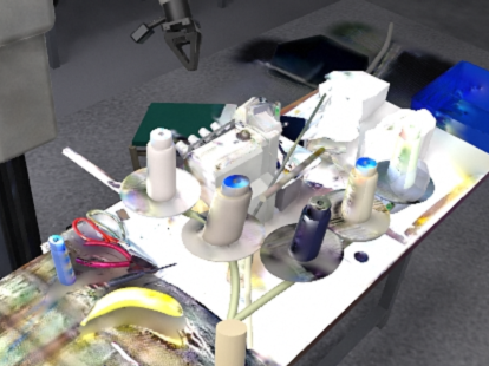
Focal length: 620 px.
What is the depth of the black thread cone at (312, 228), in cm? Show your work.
Real size: about 4.7 cm
Edge pixels: (297, 224), (325, 233)
Apparent size = sqrt((325 - 297)^2 + (233 - 224)^2) = 29 px
Depth = focal length * real size / apparent size = 620 * 4.7 / 29 = 100.5 cm
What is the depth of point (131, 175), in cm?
106.1
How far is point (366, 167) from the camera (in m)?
1.038
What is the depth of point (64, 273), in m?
1.202
